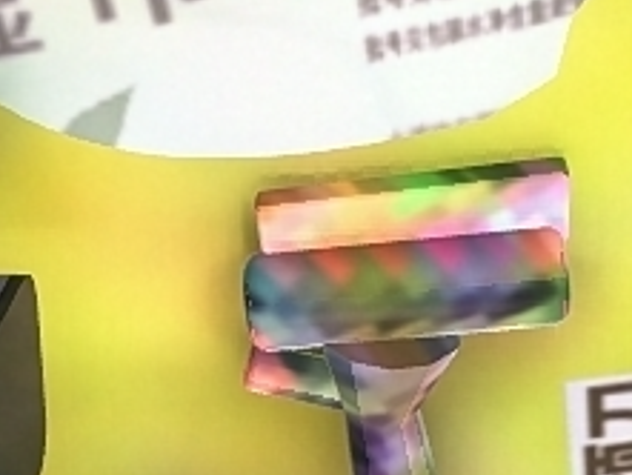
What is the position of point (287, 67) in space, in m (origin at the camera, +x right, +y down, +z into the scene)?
(-0.003, -0.018, 0.155)

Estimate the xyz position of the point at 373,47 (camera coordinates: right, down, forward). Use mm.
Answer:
(6, -20, 154)

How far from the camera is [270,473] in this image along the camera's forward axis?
0.614 ft

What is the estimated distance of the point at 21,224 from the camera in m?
0.167

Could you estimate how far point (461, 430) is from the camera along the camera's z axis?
18.3 centimetres

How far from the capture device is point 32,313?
14.5 cm

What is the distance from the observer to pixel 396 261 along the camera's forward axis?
0.159m

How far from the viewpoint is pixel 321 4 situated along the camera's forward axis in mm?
151

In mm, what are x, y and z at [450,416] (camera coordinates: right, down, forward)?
(17, 23, 182)

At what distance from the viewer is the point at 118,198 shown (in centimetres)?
16.5

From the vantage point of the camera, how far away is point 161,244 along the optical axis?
6.61 inches

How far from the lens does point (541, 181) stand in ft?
0.519
